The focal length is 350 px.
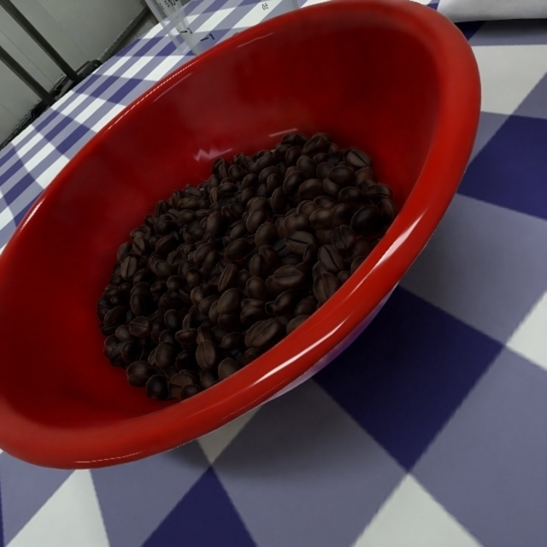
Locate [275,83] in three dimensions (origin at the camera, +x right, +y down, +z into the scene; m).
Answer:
(0.001, -0.081, 0.150)

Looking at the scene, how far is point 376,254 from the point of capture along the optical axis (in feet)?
0.181

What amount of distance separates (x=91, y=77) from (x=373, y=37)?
589mm

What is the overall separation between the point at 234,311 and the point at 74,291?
0.241ft

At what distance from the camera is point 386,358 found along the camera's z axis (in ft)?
0.336

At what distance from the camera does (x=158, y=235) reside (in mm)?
165

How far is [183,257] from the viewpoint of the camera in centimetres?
14.6

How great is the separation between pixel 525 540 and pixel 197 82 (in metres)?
0.185

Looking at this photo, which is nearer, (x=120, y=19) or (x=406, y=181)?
(x=406, y=181)

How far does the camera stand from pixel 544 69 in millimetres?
134

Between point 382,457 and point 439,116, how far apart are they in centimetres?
8.0

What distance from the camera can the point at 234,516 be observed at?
9.8 cm

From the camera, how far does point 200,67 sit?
15.4cm

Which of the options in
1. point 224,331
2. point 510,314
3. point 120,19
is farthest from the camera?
point 120,19

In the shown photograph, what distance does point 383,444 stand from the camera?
0.091m

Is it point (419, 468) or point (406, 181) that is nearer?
point (419, 468)

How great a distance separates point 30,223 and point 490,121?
183 millimetres

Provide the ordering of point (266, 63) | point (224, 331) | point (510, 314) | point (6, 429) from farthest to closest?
point (266, 63) > point (224, 331) > point (510, 314) > point (6, 429)

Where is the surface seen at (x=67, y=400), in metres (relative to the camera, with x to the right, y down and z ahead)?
(-0.054, 0.033, 0.093)

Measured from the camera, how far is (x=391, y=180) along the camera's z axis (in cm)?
11.8

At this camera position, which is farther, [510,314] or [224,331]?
[224,331]

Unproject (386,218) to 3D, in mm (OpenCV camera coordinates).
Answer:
(34, -17, 107)

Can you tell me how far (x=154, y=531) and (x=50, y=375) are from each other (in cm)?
5.6
